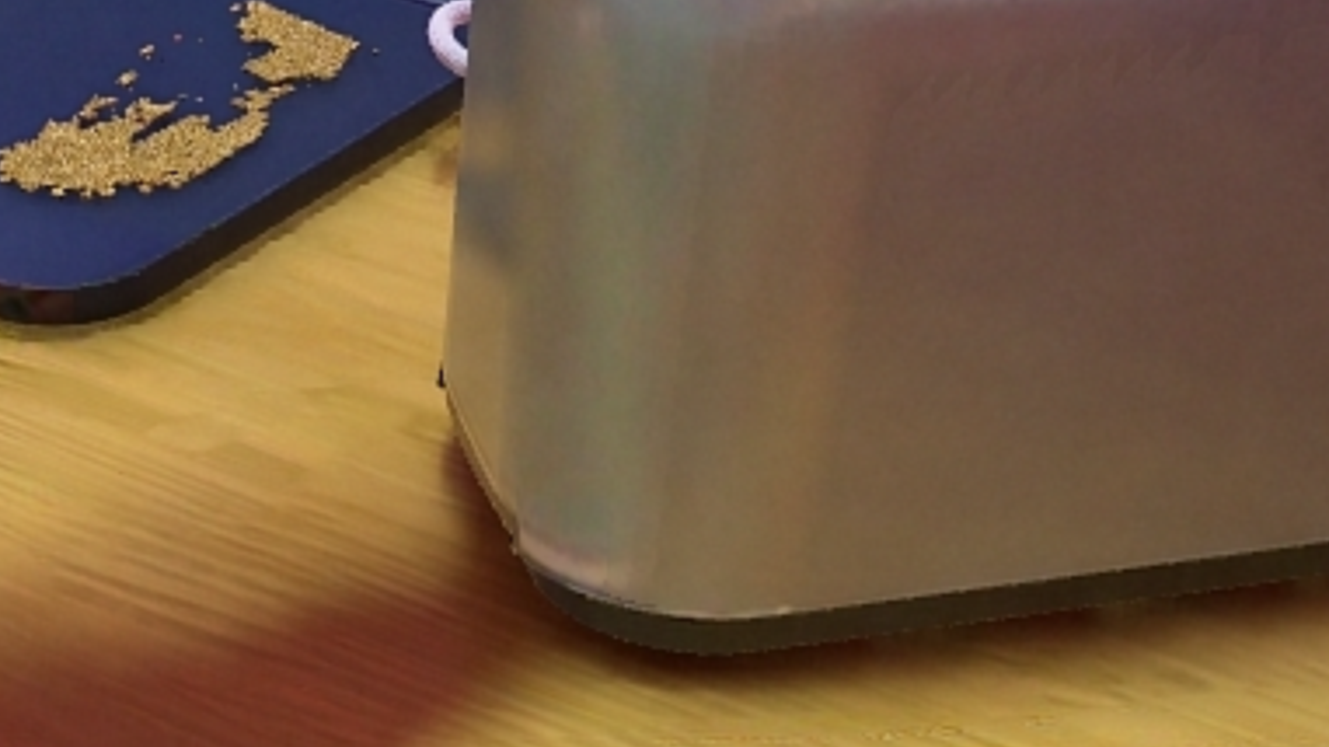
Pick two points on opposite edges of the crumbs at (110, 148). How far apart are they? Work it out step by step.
True size ≈ 5.9 cm
Edge pixels: (13, 148), (240, 148)
Size in the image = 240 − 13 = 227 px
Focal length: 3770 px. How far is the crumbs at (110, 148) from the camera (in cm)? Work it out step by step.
Distance = focal length × true size ÷ size in the image = 3770 × 5.9 ÷ 227 = 98.0 cm
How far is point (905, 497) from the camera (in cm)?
75.9
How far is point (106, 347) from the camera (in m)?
0.91
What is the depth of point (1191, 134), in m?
0.73
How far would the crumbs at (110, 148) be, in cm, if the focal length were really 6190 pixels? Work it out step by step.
Distance = focal length × true size ÷ size in the image = 6190 × 5.9 ÷ 227 = 160.9 cm
